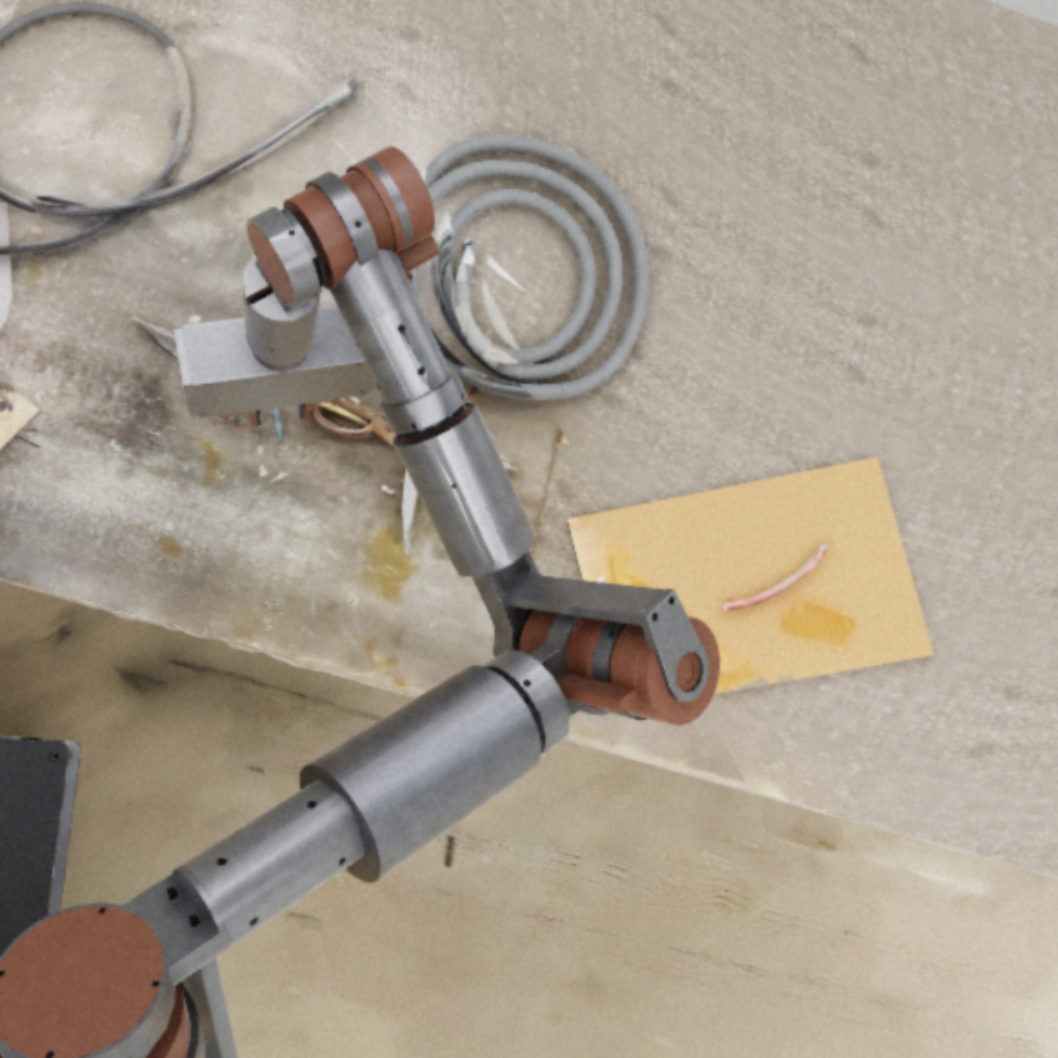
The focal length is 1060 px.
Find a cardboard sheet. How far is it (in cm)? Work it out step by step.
Pixel: (708, 571)
Edges: (730, 487), (769, 683)
Apparent span = √((769 − 730)² + (683 − 487)²) = 200 px
Real span ≈ 18.2 cm
Depth = focal length × real span ÷ apparent span = 1060 × 18.2 ÷ 200 = 96.5 cm
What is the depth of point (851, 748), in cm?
96.7
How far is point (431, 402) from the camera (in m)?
0.64
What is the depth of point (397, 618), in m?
0.93
